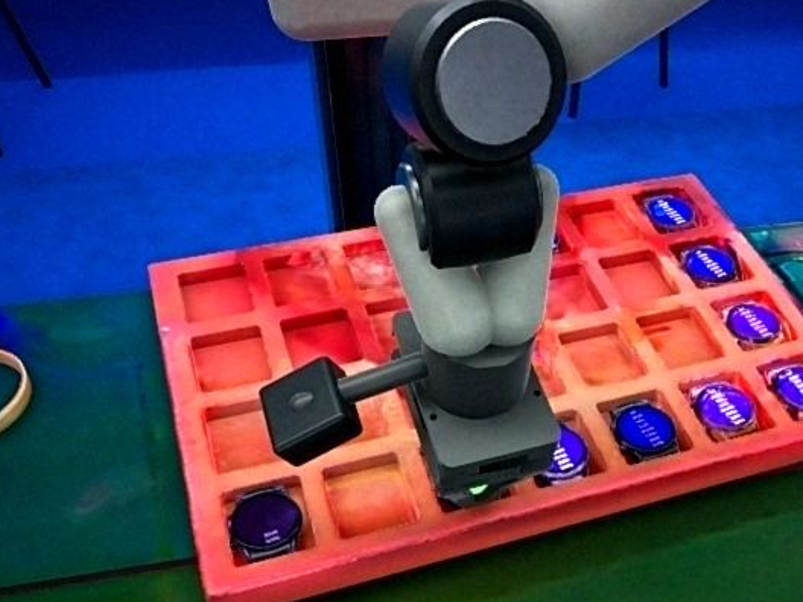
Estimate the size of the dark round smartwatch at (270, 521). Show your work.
Actual size ≈ 4.2 cm
Edges: (229, 532), (302, 514)
Apparent size = √((302 − 229)² + (532 − 514)²) = 75 px
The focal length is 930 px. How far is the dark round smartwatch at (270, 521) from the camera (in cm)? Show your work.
Distance from the camera = focal length × actual size / apparent size = 930 × 4.2 / 75 = 52.1 cm
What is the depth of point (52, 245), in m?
1.859
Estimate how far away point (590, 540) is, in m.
0.586
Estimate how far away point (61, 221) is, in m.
1.911
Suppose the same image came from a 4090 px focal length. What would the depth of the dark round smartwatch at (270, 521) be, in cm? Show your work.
Distance from the camera = focal length × actual size / apparent size = 4090 × 4.2 / 75 = 229.0 cm
